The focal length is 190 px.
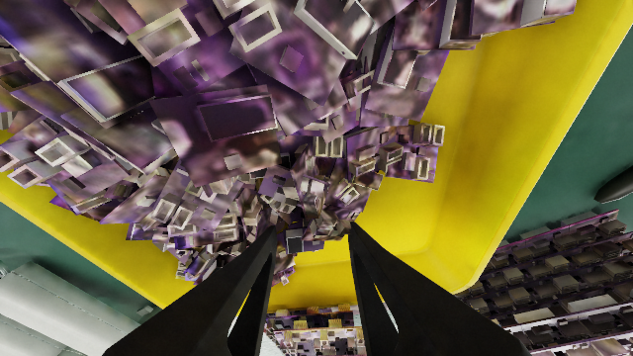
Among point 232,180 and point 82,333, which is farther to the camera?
point 82,333

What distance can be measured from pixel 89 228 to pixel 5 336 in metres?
0.214

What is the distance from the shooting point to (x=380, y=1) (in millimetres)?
50

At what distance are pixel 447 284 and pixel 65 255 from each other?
32.3 cm

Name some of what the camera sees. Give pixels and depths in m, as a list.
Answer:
- loose circuit board (368,153): 0.089 m

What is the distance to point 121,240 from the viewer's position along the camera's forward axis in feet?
0.412

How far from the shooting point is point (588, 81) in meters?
0.065

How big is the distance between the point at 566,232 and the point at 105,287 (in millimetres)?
422

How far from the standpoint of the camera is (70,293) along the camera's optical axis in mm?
171

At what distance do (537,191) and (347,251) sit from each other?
143 mm

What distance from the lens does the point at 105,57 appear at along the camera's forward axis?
47mm

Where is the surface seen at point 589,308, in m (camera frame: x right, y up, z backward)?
(0.157, -0.075, -0.109)

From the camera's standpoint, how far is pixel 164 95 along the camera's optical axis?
4.9 centimetres

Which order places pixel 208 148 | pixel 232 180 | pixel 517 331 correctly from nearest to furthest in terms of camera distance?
1. pixel 208 148
2. pixel 232 180
3. pixel 517 331

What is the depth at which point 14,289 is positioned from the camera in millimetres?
150

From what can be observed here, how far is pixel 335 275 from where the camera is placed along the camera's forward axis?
0.168m

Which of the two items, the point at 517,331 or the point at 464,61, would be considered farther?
the point at 517,331

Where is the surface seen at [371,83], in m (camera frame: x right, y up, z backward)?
(0.021, 0.036, -0.073)
